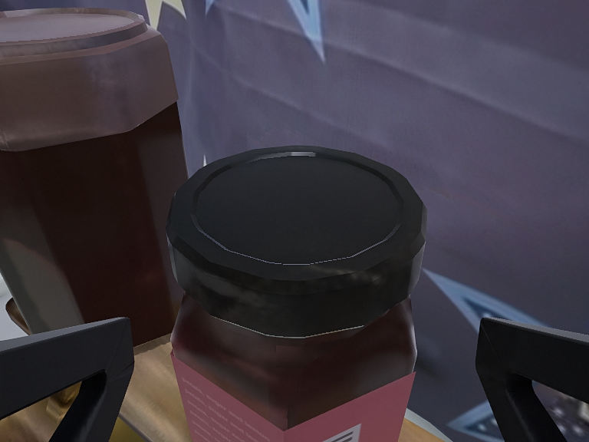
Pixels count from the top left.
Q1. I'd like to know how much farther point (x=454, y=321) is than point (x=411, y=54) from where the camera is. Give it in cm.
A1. Estimated 7.0 centimeters.

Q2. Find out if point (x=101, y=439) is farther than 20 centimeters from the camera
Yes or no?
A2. no

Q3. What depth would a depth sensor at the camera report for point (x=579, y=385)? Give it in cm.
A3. About 6.9 centimeters.

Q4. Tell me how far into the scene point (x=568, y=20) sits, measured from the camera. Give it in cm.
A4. Roughly 13.9 centimeters from the viewpoint.

